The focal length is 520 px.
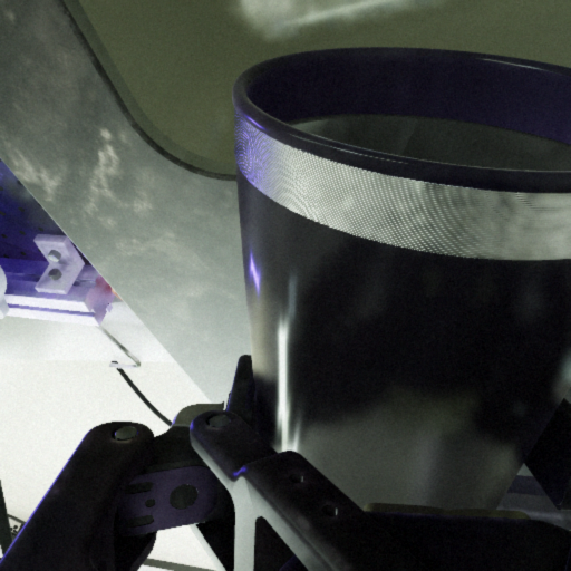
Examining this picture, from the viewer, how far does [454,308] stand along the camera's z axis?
8.1 centimetres

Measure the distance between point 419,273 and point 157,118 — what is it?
0.663ft

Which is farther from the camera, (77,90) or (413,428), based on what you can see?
(77,90)

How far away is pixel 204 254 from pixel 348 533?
23.1 centimetres

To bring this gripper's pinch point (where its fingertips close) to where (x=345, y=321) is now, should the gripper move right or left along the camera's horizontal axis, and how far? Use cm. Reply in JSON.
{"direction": "left", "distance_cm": 2.0}

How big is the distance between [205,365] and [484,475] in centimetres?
30.7

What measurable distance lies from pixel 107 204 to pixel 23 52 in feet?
0.27

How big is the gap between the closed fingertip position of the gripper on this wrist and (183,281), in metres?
0.18

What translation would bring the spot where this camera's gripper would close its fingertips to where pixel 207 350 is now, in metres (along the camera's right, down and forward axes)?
(-0.087, 0.018, 0.214)

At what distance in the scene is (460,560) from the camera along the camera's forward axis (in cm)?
8.1

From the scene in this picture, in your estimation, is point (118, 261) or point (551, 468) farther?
point (118, 261)

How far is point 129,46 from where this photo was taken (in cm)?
23.2

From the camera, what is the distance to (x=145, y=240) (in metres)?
0.29

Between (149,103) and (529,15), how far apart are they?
188 mm

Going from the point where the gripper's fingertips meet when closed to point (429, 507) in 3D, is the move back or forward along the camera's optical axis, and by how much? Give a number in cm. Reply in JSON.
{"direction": "back", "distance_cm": 7.4}

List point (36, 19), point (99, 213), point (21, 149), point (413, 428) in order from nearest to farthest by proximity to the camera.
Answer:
point (413, 428), point (36, 19), point (21, 149), point (99, 213)

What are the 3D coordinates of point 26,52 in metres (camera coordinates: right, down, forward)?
(-0.107, -0.096, 0.213)

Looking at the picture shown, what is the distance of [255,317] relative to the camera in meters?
0.12

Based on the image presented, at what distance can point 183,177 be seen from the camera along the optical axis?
0.821ft

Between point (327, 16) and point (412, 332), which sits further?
point (327, 16)

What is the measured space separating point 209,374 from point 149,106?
0.750ft

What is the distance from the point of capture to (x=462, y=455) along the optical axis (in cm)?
10.5

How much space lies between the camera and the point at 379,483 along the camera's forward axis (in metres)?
0.11

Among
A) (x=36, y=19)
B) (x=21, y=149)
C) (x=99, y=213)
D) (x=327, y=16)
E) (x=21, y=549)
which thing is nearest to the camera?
(x=21, y=549)

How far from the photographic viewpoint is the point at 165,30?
10.12 inches

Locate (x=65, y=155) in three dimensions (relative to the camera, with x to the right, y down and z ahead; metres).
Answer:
(-0.108, -0.064, 0.255)

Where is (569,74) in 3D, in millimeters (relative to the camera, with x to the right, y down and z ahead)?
(67, -50, 122)
